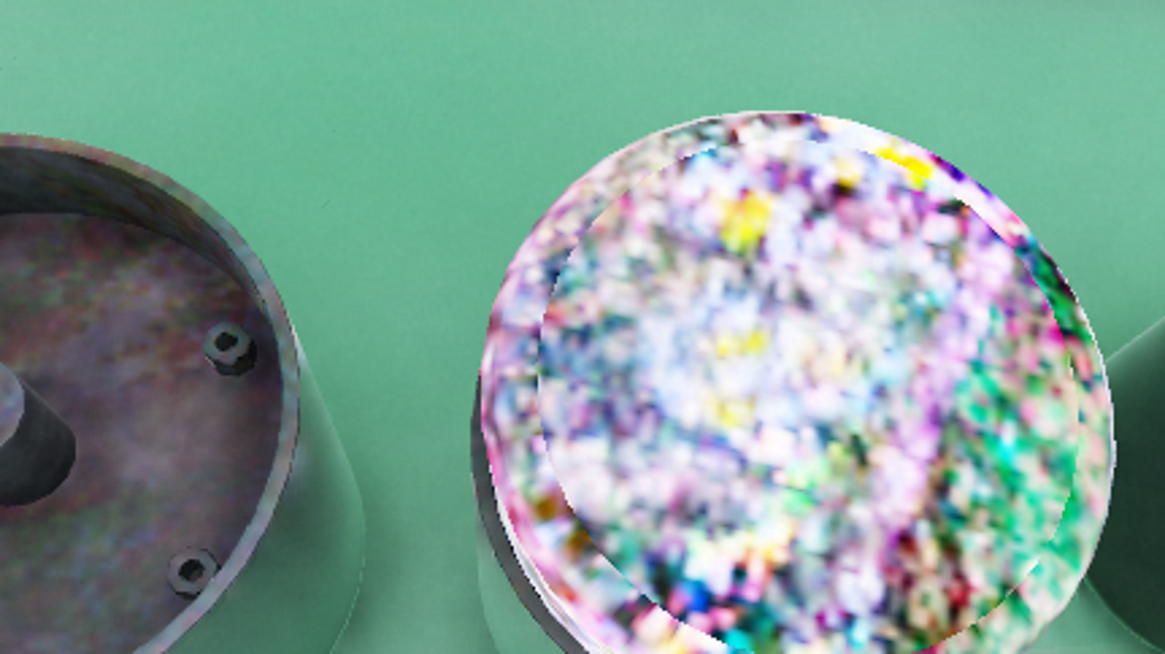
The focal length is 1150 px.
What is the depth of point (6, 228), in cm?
15.8
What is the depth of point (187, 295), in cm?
15.9
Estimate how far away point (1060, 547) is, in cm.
12.8
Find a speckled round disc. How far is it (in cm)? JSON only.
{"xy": [920, 493], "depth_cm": 12.7}
